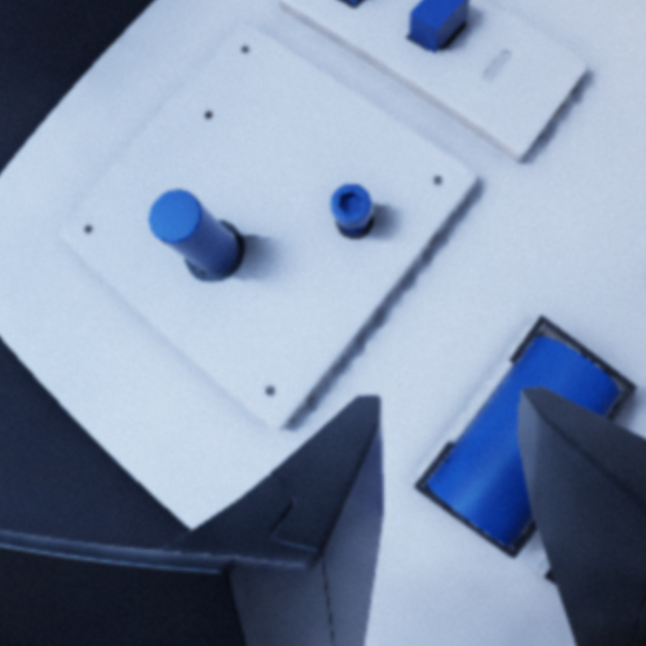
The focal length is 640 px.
[INFO] depth of the blue cylindrical peg at [185, 229] (centimeters): 17.5
[INFO] lens-to-spot at [378, 531] distance (centimeters): 9.4
[INFO] depth of the blue rectangular block at [441, 3] (centimeters): 20.2
[INFO] the spot at [514, 365] ↔ the blue cylindrical peg at [185, 229] distance (centimeters): 10.7
[INFO] the spot at [336, 273] depth estimate (centimeters): 20.9
[INFO] measured distance the blue rectangular block at [441, 3] to the spot at [378, 531] (centimeters): 18.4
[INFO] straight-line distance the spot at [34, 472] to the spot at [605, 214] (centimeters): 23.5
[INFO] the spot at [34, 472] depth value (centimeters): 22.8
